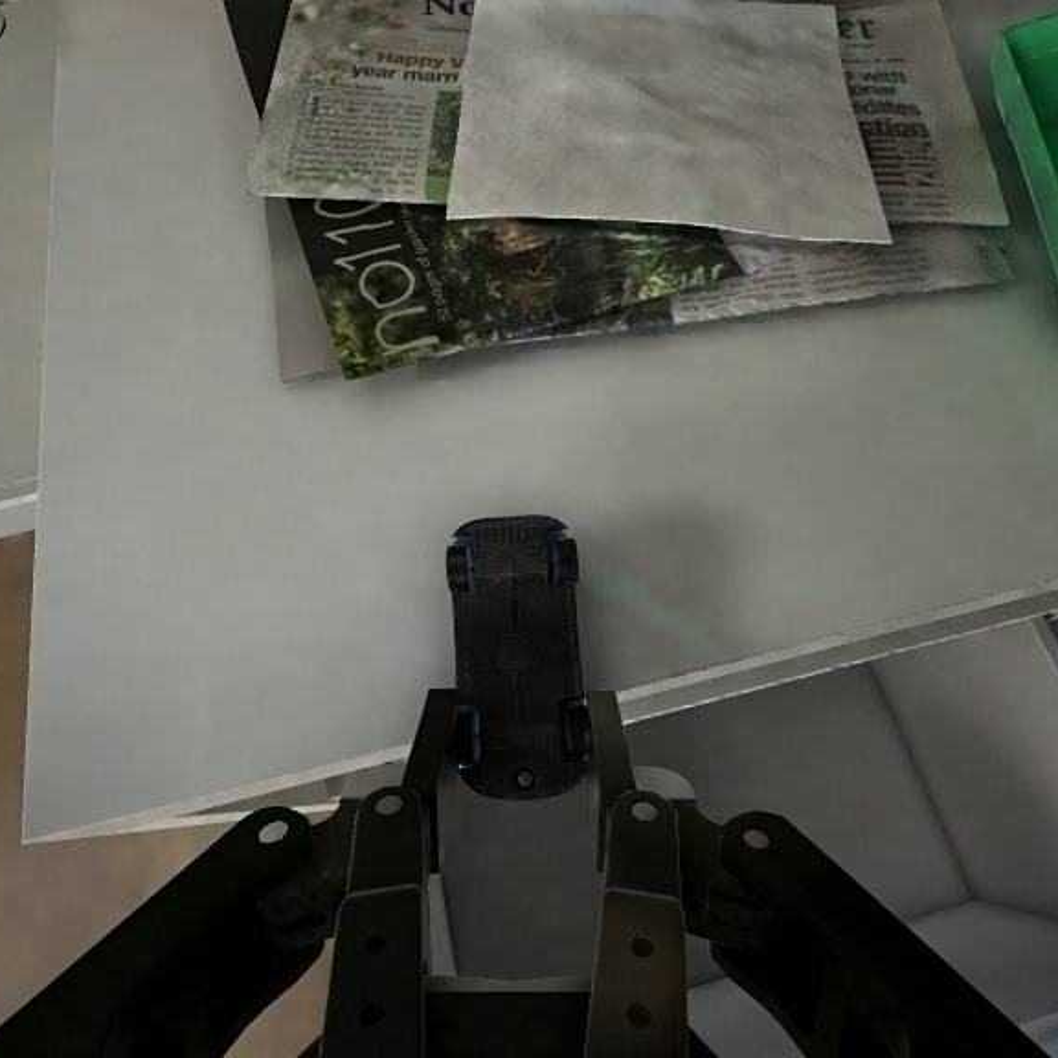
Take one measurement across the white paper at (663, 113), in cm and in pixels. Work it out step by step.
True size: about 14.7 cm
Edge pixels: (461, 102), (857, 124)
Size in the image = sqrt((857 - 461)^2 + (124 - 102)^2) = 397 px
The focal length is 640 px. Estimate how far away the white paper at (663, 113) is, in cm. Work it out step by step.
Distance from the camera = focal length * true size / size in the image = 640 * 14.7 / 397 = 23.7 cm
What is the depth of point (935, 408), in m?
0.221
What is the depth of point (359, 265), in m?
0.221
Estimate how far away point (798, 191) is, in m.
0.221
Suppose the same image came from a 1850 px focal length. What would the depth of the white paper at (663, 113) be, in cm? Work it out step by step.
Distance from the camera = focal length * true size / size in the image = 1850 * 14.7 / 397 = 68.5 cm
